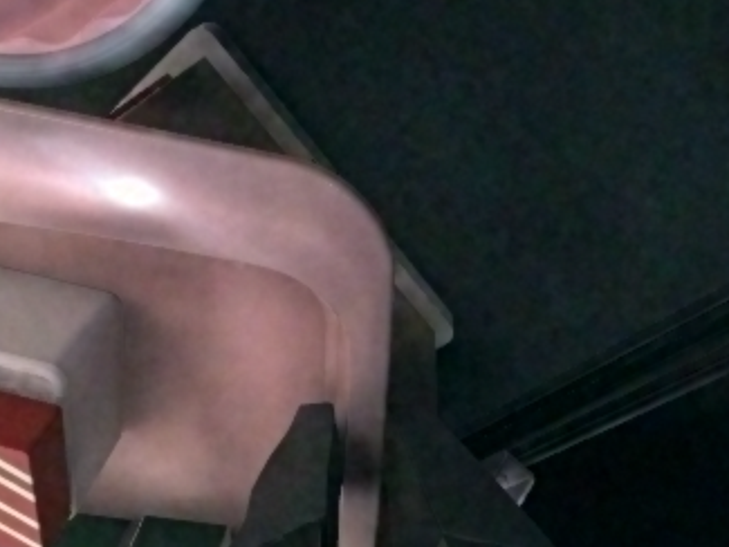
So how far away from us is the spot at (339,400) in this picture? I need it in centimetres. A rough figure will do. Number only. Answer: 10
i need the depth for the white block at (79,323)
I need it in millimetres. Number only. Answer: 87
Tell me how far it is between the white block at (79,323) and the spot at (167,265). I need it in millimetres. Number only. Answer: 17
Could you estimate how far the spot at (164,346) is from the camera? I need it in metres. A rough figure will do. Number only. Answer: 0.10
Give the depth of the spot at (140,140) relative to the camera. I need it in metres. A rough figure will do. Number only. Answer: 0.07
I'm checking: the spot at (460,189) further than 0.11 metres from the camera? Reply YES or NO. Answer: YES
